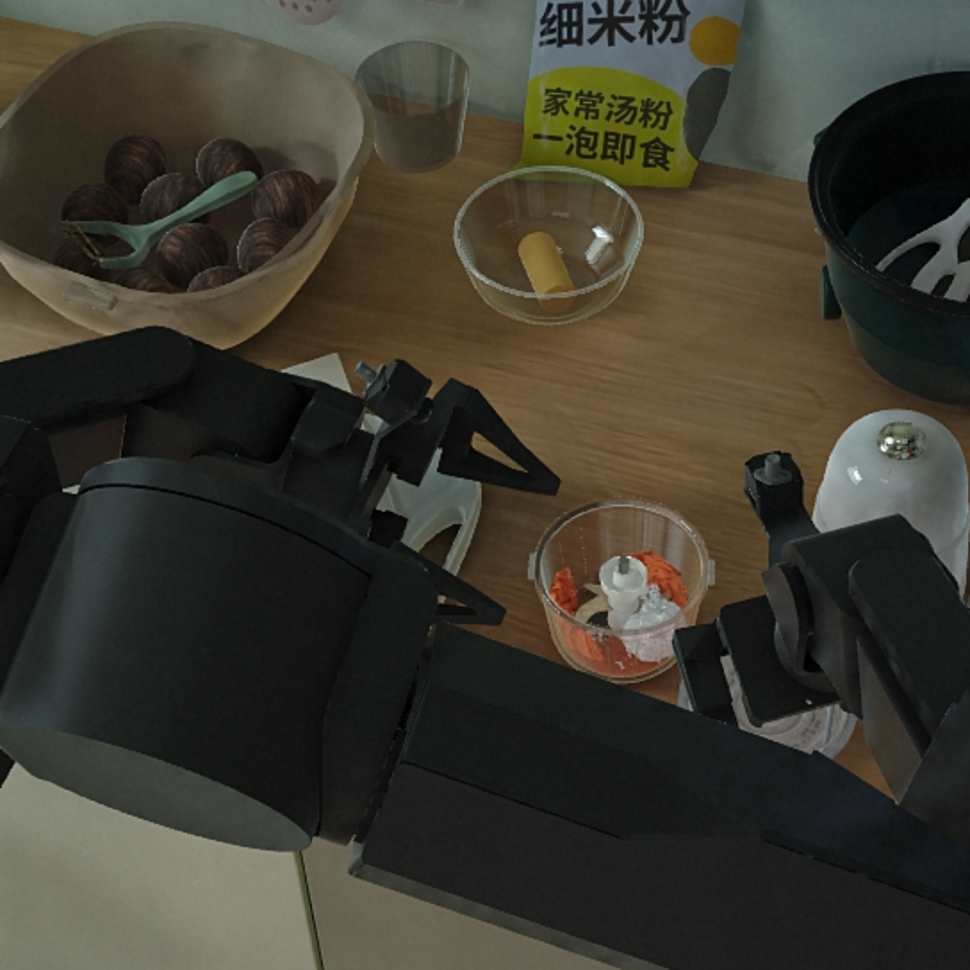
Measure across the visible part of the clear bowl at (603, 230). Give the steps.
Physical size: about 12.2 cm
Opposite edges: (455, 245), (641, 245)
Size in pixels = 641 - 455 = 186 px
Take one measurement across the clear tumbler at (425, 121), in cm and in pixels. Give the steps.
Physical size: about 9.2 cm
Opposite edges: (402, 42), (440, 169)
Size in pixels = sqrt((440 - 402)^2 + (169 - 42)^2) = 133 px
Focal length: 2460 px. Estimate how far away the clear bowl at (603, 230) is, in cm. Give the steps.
Distance = focal length * physical size / size in pixels = 2460 * 12.2 / 186 = 161.4 cm
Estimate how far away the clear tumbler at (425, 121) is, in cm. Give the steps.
Distance = focal length * physical size / size in pixels = 2460 * 9.2 / 133 = 170.2 cm
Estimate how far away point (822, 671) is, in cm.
121.6
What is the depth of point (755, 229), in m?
1.687
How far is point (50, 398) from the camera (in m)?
1.366
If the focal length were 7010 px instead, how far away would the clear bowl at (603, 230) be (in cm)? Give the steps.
Distance = focal length * physical size / size in pixels = 7010 * 12.2 / 186 = 459.8 cm
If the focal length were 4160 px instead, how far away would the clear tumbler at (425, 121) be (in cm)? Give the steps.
Distance = focal length * physical size / size in pixels = 4160 * 9.2 / 133 = 287.8 cm
